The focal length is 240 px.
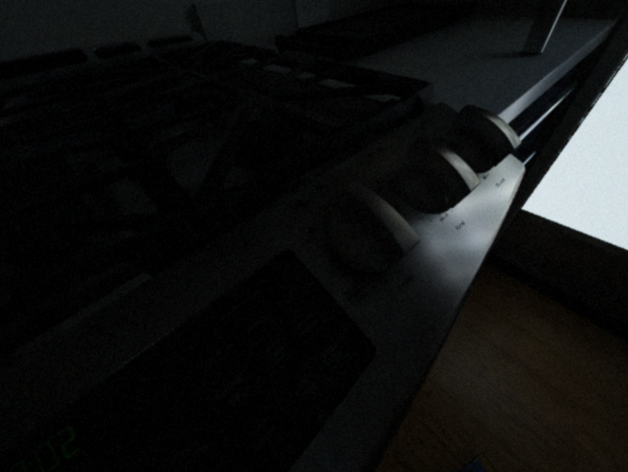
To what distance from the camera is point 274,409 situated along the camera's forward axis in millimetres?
120

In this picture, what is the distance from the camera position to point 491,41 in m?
0.47

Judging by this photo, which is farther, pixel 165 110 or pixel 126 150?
pixel 165 110

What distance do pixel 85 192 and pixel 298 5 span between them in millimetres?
734

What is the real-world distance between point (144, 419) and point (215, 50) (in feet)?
2.12

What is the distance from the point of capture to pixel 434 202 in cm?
16.3

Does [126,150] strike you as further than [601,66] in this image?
No

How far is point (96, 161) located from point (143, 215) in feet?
1.07

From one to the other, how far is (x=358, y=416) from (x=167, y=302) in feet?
0.38

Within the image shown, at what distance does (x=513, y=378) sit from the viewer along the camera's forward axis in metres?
0.80

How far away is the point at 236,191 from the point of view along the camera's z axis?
0.550ft

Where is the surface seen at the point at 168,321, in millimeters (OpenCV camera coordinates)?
(-74, 45, 130)

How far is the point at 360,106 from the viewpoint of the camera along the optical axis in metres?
0.33

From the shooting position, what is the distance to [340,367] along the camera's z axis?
13.1cm

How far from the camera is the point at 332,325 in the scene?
0.14 metres

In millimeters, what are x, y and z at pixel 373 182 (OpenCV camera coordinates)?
(48, -41, 184)
